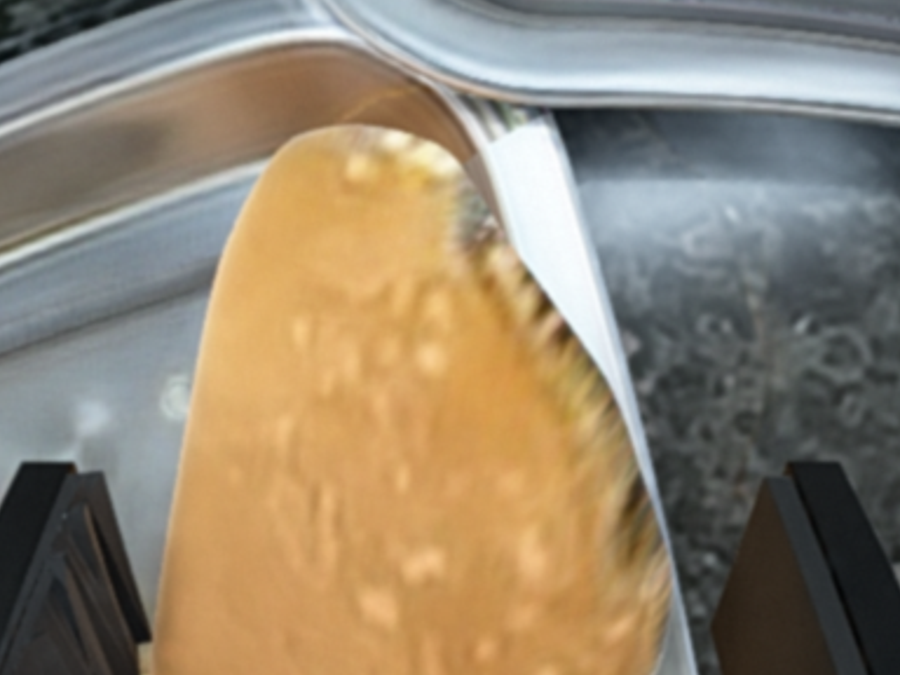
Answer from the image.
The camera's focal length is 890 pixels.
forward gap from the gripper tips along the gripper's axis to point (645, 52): 5.3 cm
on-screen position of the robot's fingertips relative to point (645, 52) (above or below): below
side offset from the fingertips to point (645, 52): 3.0 cm to the right
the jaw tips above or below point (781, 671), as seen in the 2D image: above
